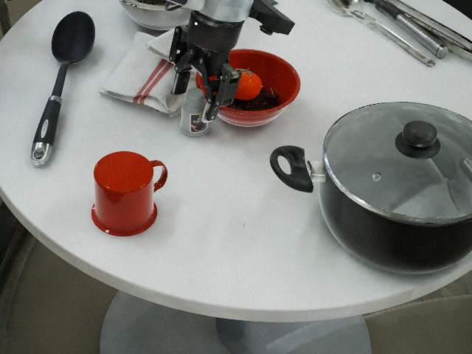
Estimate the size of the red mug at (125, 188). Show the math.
True size: about 11.6 cm
Edge pixels: (113, 235), (136, 152)
Size in pixels = sqrt((136 - 113)^2 + (235 - 152)^2) = 86 px
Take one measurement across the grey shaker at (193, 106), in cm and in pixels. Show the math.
True size: about 7.8 cm
Edge pixels: (193, 87), (193, 137)
Size in pixels = 137 - 87 = 50 px
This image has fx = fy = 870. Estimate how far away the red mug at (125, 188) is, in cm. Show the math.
Depth = focal length * true size / size in pixels = 870 * 11.6 / 86 = 117.3 cm
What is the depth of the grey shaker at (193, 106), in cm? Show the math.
Depth = focal length * true size / size in pixels = 870 * 7.8 / 50 = 135.7 cm
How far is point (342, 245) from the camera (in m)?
1.192
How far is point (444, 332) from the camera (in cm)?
199.4
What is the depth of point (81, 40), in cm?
147.6
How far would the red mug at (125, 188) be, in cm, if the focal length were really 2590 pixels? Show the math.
Depth = focal length * true size / size in pixels = 2590 * 11.6 / 86 = 349.3 cm
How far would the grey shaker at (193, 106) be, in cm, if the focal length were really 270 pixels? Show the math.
Depth = focal length * true size / size in pixels = 270 * 7.8 / 50 = 42.1 cm
